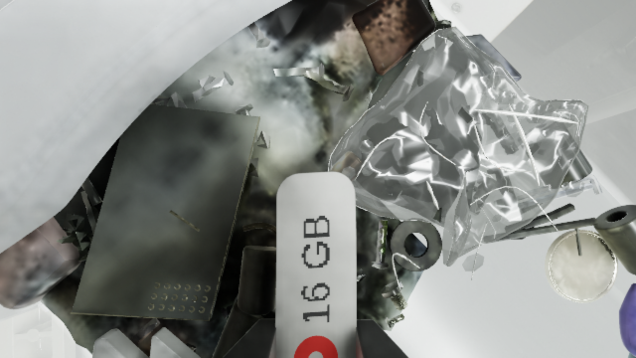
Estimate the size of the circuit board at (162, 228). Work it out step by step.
Real size: about 5.2 cm
Edge pixels: (140, 317), (192, 109)
Size in the image = sqrt((192 - 140)^2 + (317 - 109)^2) = 214 px
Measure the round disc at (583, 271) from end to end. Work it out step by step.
Real size: about 2.2 cm
Edge pixels: (557, 237), (603, 297)
Size in the image = sqrt((603 - 557)^2 + (297 - 237)^2) = 76 px
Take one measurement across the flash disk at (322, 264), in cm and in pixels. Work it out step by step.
Real size: about 1.7 cm
Edge pixels: (276, 264), (356, 264)
Size in the image = 356 - 276 = 80 px
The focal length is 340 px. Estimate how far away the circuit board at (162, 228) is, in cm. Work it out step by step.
Depth = focal length * real size / size in the image = 340 * 5.2 / 214 = 8.3 cm
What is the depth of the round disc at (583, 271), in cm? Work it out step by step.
Depth = focal length * real size / size in the image = 340 * 2.2 / 76 = 9.8 cm
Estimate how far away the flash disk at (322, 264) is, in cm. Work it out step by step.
Depth = focal length * real size / size in the image = 340 * 1.7 / 80 = 7.2 cm
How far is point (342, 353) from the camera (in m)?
0.068
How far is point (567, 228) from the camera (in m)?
0.099
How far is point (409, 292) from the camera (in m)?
0.098
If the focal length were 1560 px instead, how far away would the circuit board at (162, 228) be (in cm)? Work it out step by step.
Depth = focal length * real size / size in the image = 1560 * 5.2 / 214 = 37.9 cm
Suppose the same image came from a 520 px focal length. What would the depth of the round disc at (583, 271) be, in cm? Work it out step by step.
Depth = focal length * real size / size in the image = 520 * 2.2 / 76 = 15.1 cm
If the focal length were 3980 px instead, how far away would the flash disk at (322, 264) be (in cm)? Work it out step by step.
Depth = focal length * real size / size in the image = 3980 * 1.7 / 80 = 84.6 cm
